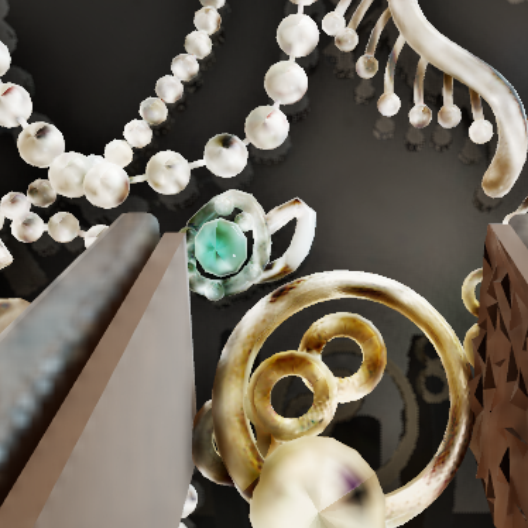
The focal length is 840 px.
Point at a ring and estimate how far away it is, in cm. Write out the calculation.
Location: (230, 244)
Edge pixels: (231, 189), (263, 282)
Apparent size = √((263 - 231)² + (282 - 189)²) = 98 px
Real size ≈ 1.4 cm
Depth = focal length × real size / apparent size = 840 × 1.4 / 98 = 12.0 cm
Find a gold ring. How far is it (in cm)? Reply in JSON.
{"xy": [308, 501], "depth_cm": 7.6}
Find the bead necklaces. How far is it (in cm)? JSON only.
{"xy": [71, 178], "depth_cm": 11.2}
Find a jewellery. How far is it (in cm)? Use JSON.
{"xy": [511, 139], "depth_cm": 11.8}
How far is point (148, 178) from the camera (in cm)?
11.7
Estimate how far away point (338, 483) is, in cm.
7.7
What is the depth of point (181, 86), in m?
0.12
